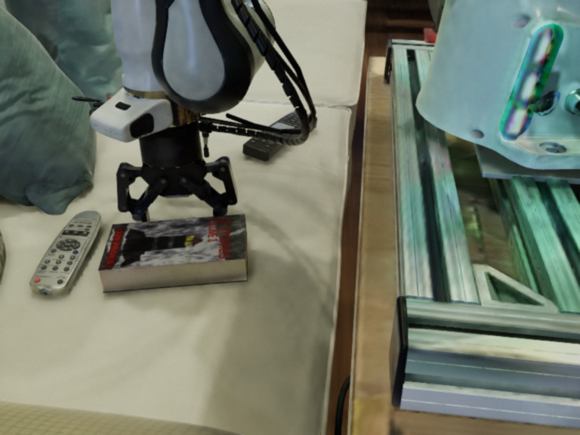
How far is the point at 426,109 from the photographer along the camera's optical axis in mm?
487

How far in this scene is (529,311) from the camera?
32.8cm

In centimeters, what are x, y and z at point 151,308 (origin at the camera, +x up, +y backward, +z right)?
(-10.4, -76.8, -15.8)

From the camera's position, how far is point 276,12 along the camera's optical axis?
1920mm

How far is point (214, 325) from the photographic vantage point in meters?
0.73

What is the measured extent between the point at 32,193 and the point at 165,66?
416 mm

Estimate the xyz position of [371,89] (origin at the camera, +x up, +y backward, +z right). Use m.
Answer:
(0.135, -0.710, 0.086)

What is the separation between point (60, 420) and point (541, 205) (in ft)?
1.07

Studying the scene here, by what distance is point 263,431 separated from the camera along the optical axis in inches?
24.78

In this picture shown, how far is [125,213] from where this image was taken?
3.130 feet

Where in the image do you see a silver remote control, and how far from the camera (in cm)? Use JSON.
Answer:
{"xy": [57, 259], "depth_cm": 82.7}

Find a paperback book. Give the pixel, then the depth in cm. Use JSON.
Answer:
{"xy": [191, 245], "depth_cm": 81.6}

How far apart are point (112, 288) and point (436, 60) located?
48.6cm

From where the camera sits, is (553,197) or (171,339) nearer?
(553,197)

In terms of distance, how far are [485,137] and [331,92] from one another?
1.00 metres

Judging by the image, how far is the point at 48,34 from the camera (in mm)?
1207

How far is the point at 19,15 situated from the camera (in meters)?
1.21

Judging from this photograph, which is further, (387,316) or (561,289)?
(387,316)

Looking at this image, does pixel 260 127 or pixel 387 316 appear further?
pixel 260 127
